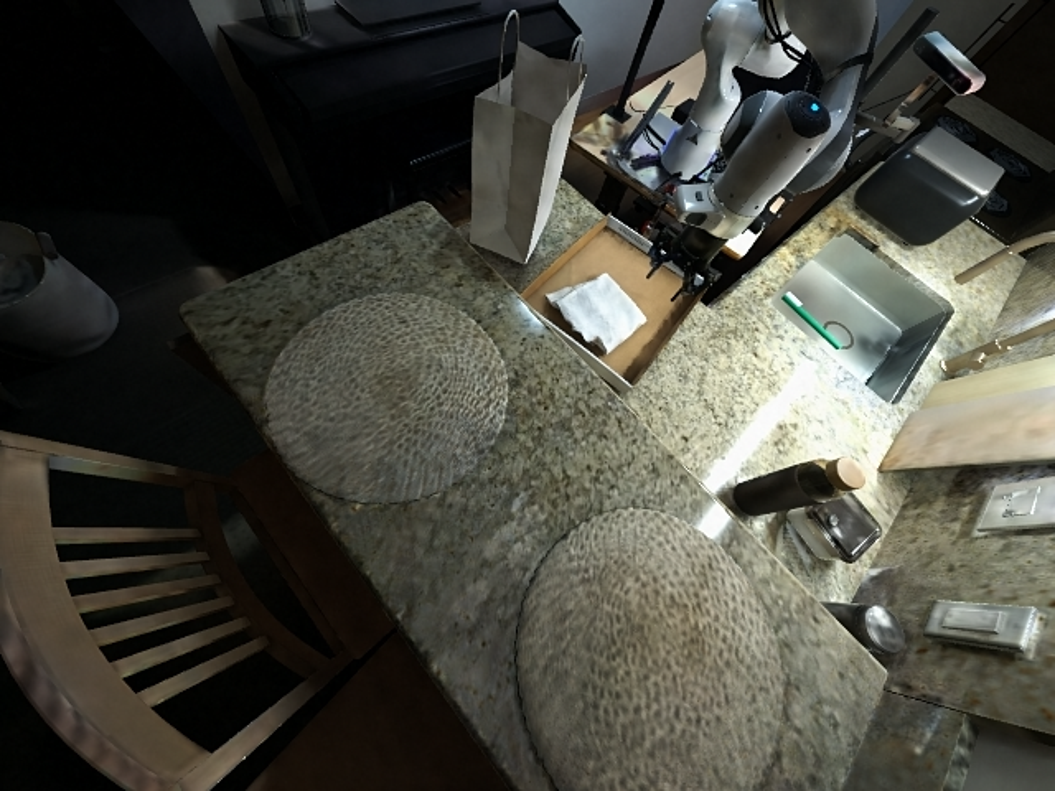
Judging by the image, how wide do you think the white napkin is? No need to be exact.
About 17 centimetres

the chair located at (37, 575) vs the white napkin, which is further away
The white napkin

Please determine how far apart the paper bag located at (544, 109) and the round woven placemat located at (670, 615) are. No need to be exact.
About 99 centimetres

